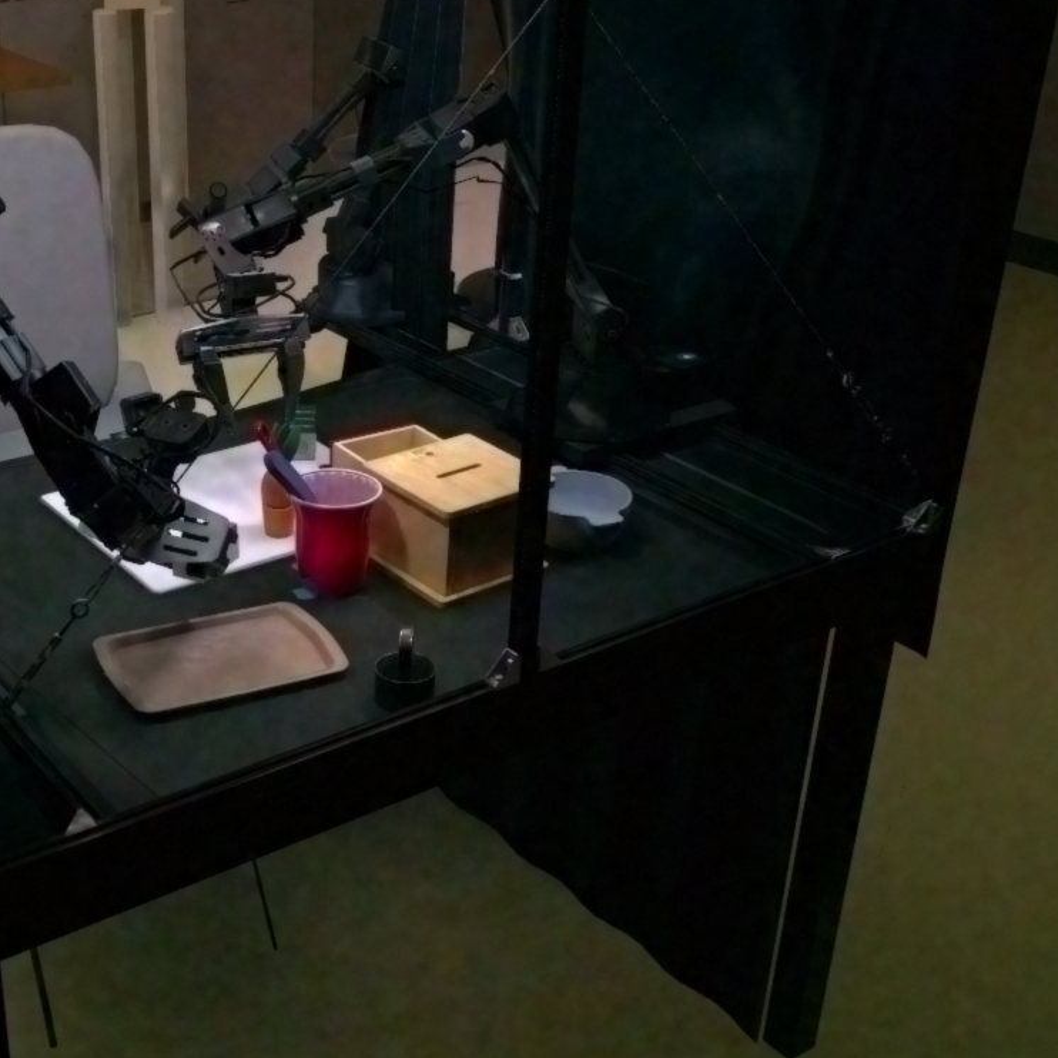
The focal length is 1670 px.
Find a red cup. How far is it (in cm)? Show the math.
Location: (337, 535)
Edge pixels: (331, 467), (338, 594)
Size in pixels = √((338 − 331)² + (594 − 467)²) = 127 px
Actual size ≈ 13.5 cm
Distance from the camera = focal length × actual size ÷ size in pixels = 1670 × 13.5 ÷ 127 = 177.5 cm
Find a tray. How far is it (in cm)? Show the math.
Location: (220, 662)
Edge pixels: (108, 679), (332, 636)
Size in pixels = √((332 − 108)² + (679 − 636)²) = 228 px
Actual size ≈ 22.7 cm
Distance from the camera = focal length × actual size ÷ size in pixels = 1670 × 22.7 ÷ 228 = 166.3 cm
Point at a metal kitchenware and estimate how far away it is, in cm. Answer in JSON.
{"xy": [398, 682], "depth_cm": 152.6}
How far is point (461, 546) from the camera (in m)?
1.707
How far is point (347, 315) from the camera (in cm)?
244.8
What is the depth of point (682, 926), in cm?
227.8
